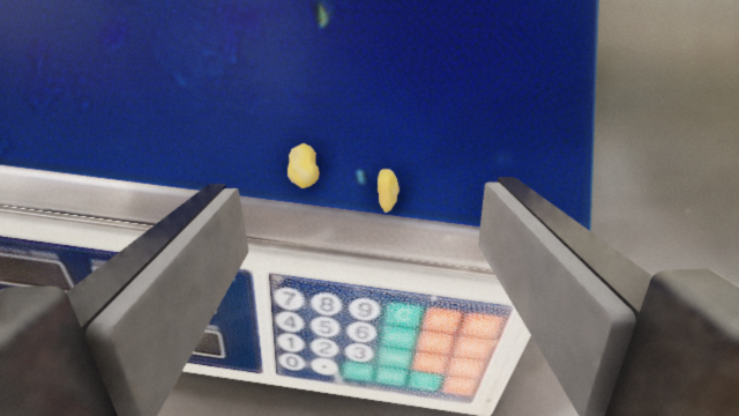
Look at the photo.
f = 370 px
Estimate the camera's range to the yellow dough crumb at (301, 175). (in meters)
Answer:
0.126 m
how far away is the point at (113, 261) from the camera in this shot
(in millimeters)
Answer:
55 mm
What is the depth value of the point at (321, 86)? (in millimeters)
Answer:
137 mm
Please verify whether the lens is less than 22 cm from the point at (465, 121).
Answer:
yep
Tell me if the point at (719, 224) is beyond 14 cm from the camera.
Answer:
yep
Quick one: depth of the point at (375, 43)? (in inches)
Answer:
5.5 in
